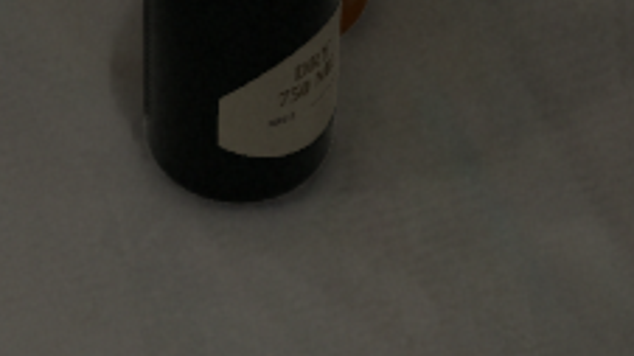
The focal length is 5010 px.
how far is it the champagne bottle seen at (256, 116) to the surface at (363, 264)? 0.1m
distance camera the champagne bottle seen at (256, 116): 2.2m
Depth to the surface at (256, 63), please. 2.2m
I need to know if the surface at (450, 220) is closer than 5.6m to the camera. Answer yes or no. Yes
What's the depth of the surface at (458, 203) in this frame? 2.3m
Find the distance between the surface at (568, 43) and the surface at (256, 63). 0.2m
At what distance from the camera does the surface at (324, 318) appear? 2.3m
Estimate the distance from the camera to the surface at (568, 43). 2.4m
